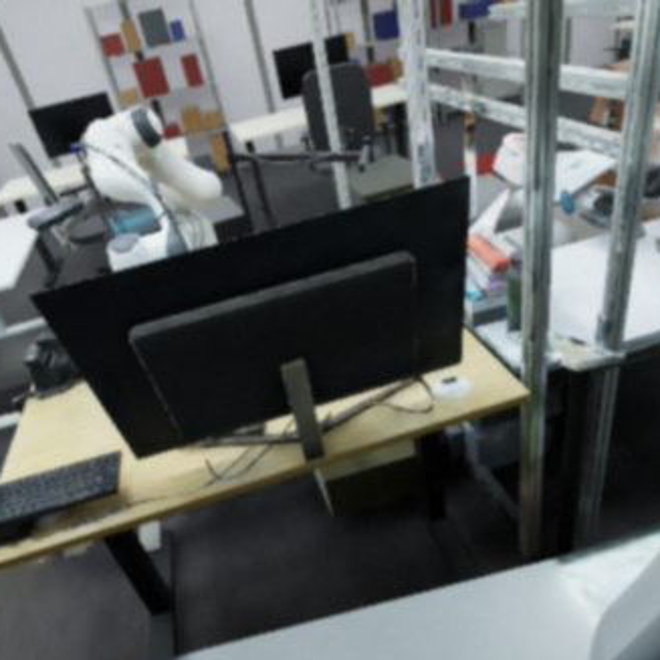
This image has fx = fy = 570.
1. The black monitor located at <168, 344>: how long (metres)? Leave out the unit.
0.721
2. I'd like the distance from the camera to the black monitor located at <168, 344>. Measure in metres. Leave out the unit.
0.943
